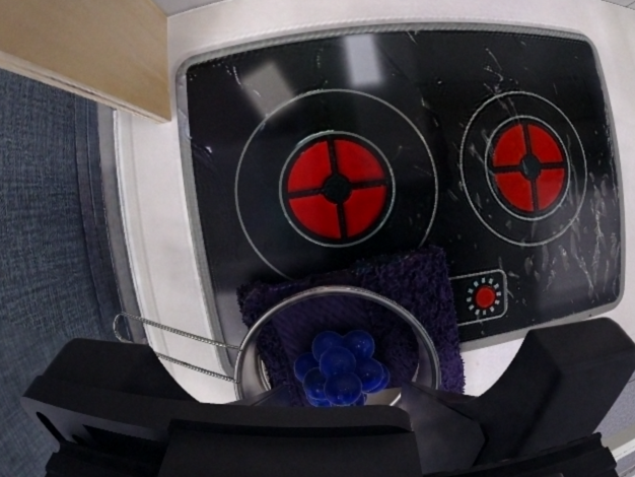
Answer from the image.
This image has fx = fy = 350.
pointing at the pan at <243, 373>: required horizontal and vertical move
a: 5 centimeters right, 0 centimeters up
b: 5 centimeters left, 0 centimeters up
b
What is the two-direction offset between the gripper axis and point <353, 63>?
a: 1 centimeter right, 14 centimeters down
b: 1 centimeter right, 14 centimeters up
b
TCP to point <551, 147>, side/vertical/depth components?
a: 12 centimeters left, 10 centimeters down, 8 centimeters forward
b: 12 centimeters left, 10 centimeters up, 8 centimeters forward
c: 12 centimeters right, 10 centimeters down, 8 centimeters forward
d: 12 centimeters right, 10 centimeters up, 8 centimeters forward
d
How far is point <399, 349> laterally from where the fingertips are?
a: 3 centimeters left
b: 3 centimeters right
b
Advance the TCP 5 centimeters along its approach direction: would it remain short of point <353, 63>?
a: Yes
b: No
a
